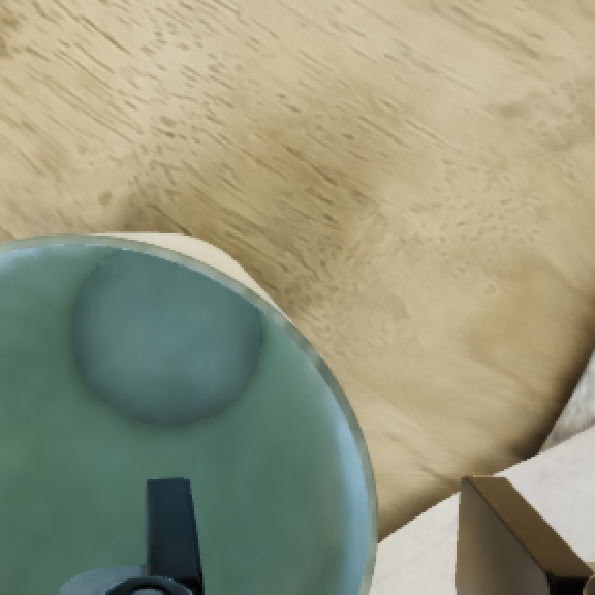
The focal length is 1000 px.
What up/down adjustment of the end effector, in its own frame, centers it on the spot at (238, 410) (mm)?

11 millimeters down

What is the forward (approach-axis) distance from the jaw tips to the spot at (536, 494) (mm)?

87 millimeters

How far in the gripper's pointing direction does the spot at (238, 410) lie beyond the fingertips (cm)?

10.0 centimeters

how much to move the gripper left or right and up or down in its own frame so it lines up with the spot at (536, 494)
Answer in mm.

72 millimeters to the right, 31 millimeters down

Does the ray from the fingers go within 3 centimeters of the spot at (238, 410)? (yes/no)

Yes

